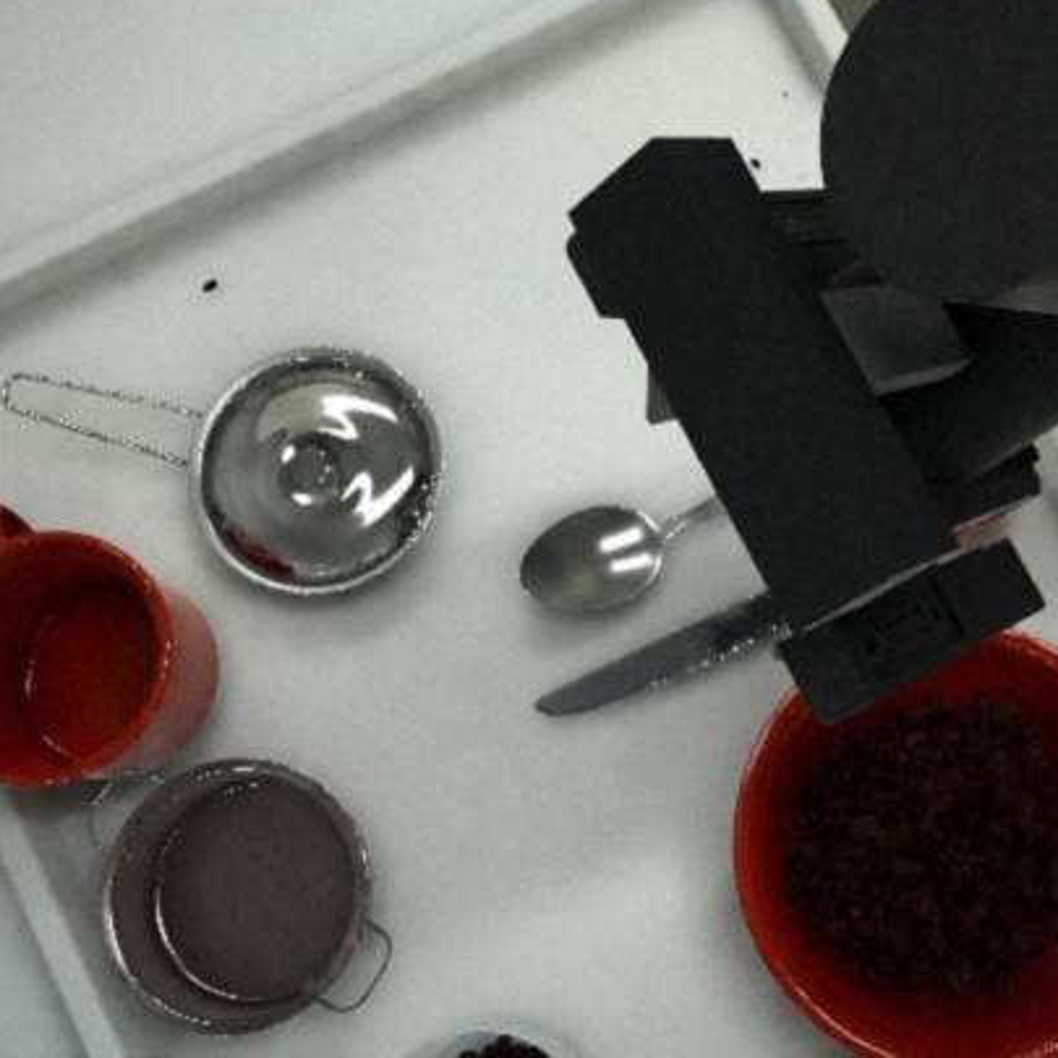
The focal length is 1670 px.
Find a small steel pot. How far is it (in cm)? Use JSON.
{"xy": [262, 897], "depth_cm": 65.3}
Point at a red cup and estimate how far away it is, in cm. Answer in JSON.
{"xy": [9, 636], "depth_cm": 65.3}
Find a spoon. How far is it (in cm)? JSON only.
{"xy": [581, 560], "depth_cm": 67.9}
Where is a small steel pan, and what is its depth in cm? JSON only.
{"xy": [393, 377], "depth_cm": 67.5}
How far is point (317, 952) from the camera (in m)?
0.649
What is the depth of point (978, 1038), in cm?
61.0
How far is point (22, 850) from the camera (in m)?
0.631
